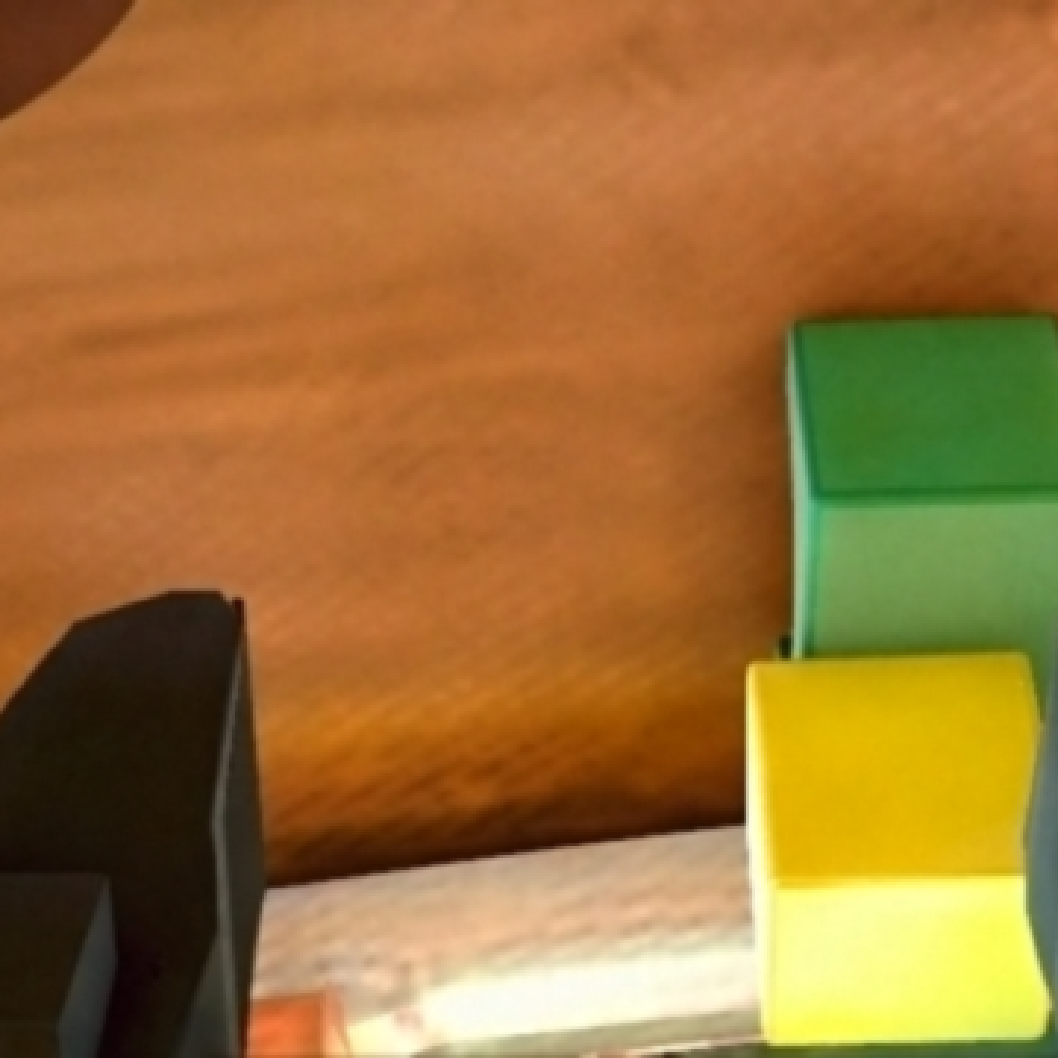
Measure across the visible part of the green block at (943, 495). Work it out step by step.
Actual span ≈ 3.7 cm
Edge pixels: (937, 655), (950, 318)
Span in the image = √((950 - 937)² + (655 - 318)²) = 337 px
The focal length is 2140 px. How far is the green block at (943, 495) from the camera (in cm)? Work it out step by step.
Distance = focal length × actual span / span in the image = 2140 × 3.7 / 337 = 23.5 cm
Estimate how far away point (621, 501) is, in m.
0.255
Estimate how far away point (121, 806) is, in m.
0.120
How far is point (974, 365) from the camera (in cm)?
22.7
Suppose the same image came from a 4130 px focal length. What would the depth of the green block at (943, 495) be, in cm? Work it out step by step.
Distance = focal length × actual span / span in the image = 4130 × 3.7 / 337 = 45.3 cm
